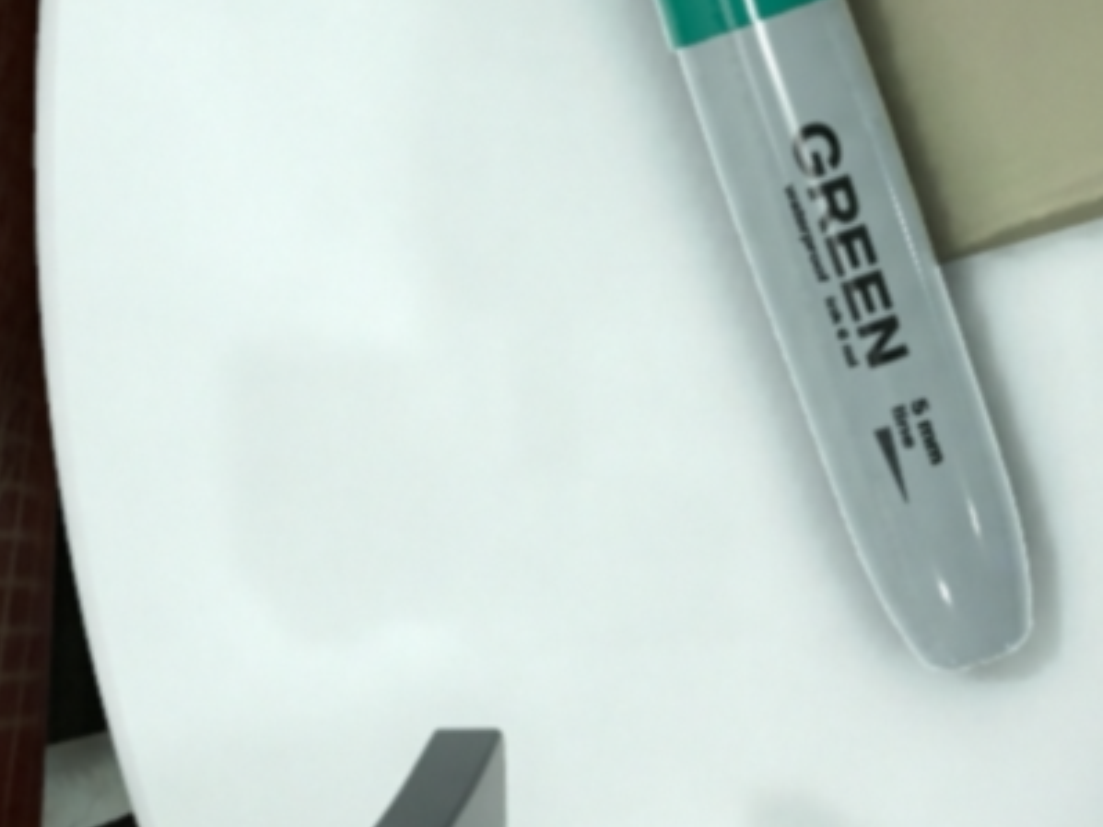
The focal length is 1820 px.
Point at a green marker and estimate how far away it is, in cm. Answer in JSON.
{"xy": [814, 217], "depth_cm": 21.7}
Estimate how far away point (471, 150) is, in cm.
23.0
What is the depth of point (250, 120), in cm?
22.9
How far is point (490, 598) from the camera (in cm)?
24.1
